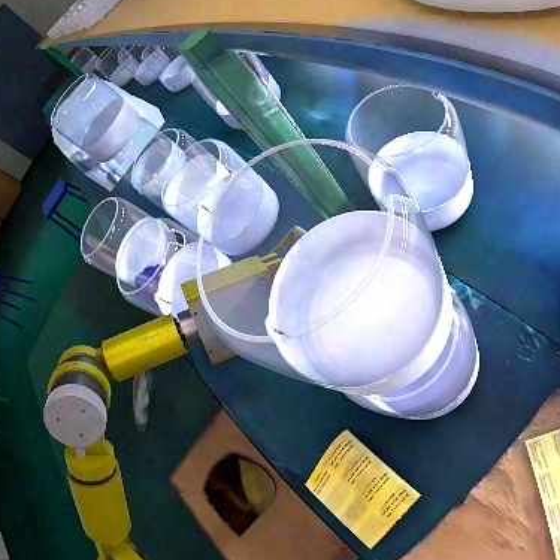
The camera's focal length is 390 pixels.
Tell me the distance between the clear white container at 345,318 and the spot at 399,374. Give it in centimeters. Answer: Best guess: 12.4 cm.
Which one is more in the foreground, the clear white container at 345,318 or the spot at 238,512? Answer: The closer one is the clear white container at 345,318.
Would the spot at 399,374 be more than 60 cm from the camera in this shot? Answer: No
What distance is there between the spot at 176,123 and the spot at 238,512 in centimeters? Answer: Approximately 121.3 cm.
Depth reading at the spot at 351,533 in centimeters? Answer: I'd estimate 50.3 cm.
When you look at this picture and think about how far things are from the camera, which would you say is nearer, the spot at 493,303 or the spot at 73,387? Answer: The spot at 73,387 is nearer.
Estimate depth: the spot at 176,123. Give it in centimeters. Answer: The depth is 125.2 cm.
